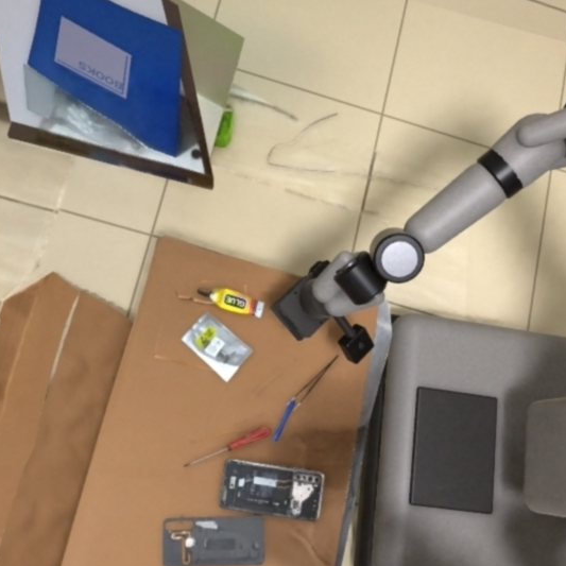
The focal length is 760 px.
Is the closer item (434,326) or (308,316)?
(308,316)

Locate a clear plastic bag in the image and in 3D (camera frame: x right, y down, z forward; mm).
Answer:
(78, 120), at (-374, -296, 1372)

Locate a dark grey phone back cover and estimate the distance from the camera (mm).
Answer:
(220, 549), 1151 mm

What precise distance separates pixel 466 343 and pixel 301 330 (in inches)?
16.82

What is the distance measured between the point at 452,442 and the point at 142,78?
865 millimetres

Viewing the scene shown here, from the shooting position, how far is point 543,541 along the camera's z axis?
1321 mm

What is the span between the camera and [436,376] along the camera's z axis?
1.34 m

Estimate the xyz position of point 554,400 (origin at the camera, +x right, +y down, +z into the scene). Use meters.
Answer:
(0.404, 0.175, 1.140)

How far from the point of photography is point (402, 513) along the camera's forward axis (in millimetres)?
1283

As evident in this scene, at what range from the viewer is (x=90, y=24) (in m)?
1.41

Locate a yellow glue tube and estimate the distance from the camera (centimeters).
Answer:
(232, 302), 122.9 centimeters

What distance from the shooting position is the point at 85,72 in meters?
1.38

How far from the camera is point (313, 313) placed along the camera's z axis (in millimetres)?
1054

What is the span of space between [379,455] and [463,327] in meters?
0.28

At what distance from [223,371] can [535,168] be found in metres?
0.57

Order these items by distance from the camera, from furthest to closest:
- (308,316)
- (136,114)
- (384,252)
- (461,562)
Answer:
(136,114) → (461,562) → (308,316) → (384,252)

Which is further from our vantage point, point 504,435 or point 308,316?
point 504,435

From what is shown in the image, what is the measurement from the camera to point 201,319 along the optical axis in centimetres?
121.8

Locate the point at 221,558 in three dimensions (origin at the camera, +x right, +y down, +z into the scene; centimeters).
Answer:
(-9.3, 41.5, 114.8)

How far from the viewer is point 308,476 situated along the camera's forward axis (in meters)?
1.19

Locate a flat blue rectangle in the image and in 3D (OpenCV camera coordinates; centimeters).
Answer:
(83, 47), at (-36.9, -43.6, 139.0)

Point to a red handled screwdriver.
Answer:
(233, 445)

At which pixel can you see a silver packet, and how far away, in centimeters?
(219, 348), 121.2 centimeters
